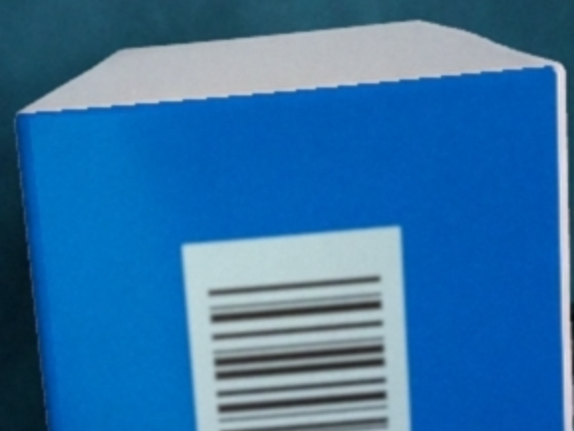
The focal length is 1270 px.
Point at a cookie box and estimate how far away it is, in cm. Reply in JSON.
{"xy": [287, 336], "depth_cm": 12.4}
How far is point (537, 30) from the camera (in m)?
0.32
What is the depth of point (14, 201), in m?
0.20
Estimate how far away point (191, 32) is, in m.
0.23
